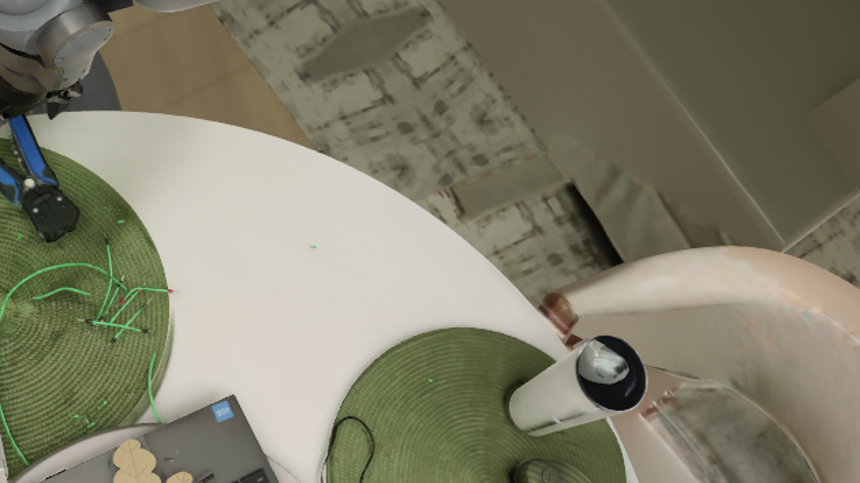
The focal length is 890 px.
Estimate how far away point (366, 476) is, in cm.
98.2
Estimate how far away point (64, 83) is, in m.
0.691
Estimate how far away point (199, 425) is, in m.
0.901
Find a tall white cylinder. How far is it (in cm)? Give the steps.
Location: (620, 386)
Endpoints: (567, 354), (586, 422)
Apparent span = sqrt((586 - 567)**2 + (422 - 354)**2) = 71 px
Physical span ~ 7.6 cm
Distance = focal length * physical span / apparent span = 890 * 7.6 / 71 = 95.3 cm
